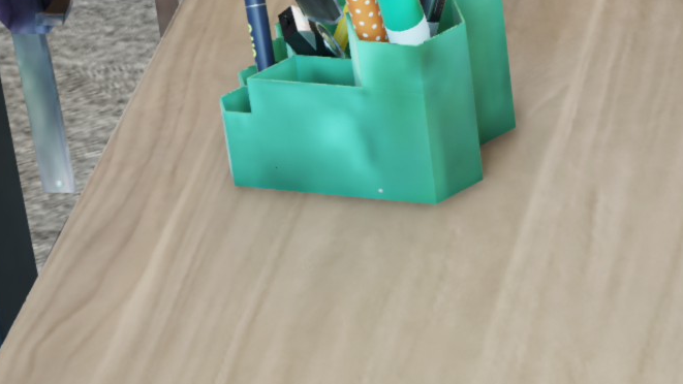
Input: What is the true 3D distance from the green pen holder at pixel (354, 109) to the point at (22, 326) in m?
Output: 0.2
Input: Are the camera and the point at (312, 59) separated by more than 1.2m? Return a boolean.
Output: True
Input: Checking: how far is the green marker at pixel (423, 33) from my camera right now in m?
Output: 1.8
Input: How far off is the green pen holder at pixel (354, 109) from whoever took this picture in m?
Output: 1.8
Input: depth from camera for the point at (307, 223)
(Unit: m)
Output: 1.8
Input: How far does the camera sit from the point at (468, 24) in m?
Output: 1.8
